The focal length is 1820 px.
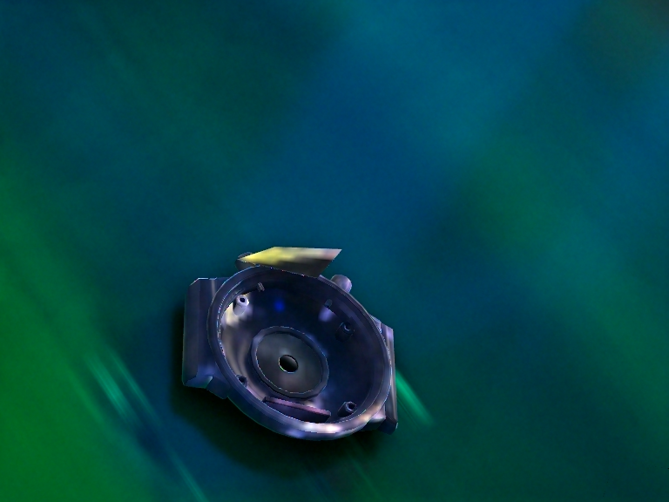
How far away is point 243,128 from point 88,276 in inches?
2.69

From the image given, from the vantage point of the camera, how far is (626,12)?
54.9 cm

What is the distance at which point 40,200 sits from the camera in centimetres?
40.5

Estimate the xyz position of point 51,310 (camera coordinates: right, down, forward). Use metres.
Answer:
(-0.060, 0.013, 0.388)

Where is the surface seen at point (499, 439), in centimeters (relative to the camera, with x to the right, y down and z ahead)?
(3.8, 4.4, 42.2)

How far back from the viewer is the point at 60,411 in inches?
14.72

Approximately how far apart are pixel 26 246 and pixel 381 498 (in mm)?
95

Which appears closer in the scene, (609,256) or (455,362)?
(455,362)

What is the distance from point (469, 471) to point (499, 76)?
0.135 m

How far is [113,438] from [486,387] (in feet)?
0.323

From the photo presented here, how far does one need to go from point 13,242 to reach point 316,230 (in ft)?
0.256

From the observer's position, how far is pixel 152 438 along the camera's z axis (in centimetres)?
38.0

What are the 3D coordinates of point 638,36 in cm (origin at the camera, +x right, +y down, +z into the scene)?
(9.1, -6.4, 54.4)

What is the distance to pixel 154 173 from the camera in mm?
425

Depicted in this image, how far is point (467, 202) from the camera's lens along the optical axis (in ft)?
1.530

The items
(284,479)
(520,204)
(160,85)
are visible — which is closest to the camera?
(284,479)

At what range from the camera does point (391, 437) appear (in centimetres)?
40.8

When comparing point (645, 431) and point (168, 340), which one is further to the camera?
point (645, 431)

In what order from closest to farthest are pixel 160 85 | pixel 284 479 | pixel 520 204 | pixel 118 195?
pixel 284 479, pixel 118 195, pixel 160 85, pixel 520 204

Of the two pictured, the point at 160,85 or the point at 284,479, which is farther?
the point at 160,85

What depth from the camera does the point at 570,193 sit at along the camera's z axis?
19.15 inches

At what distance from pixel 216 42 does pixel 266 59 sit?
14mm

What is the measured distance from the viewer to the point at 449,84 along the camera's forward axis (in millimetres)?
492
